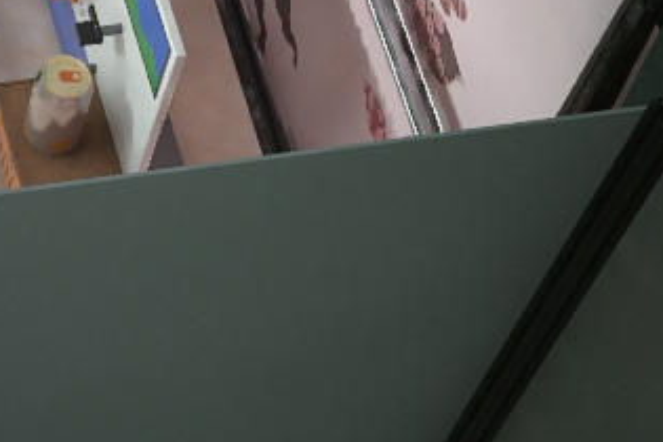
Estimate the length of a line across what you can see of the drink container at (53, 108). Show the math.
Actual span: about 6.3 cm
Edges: (30, 96), (85, 111)
Span in pixels = sqrt((85 - 30)^2 + (111 - 96)^2) = 57 px
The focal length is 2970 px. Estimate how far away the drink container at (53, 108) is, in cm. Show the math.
Distance from the camera = focal length * actual span / span in pixels = 2970 * 6.3 / 57 = 328.3 cm
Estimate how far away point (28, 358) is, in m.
2.67
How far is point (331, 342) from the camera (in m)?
2.79
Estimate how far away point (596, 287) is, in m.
2.73
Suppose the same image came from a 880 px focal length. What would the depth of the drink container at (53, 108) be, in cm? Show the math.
Distance from the camera = focal length * actual span / span in pixels = 880 * 6.3 / 57 = 97.3 cm
